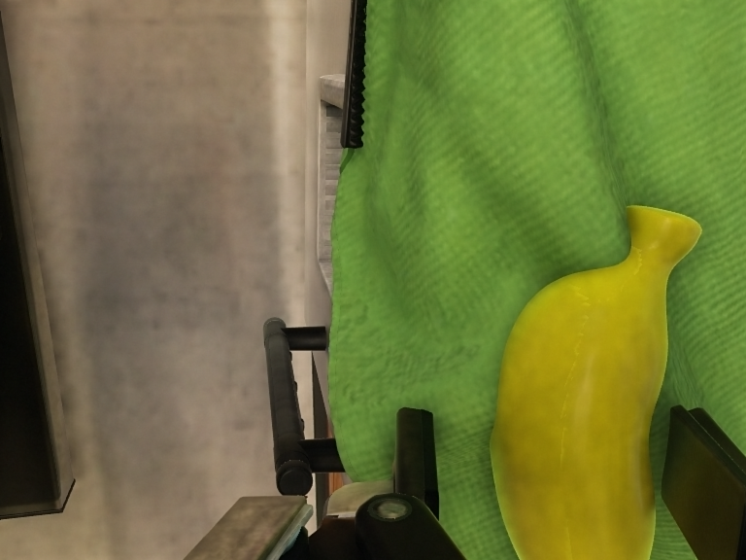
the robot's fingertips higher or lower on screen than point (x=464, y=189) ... Lower.
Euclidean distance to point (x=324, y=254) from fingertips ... 10 in.
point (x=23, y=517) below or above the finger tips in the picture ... Below.
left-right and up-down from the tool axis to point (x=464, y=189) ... Left by 1 in, up by 2 in.
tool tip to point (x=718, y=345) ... 2 in.
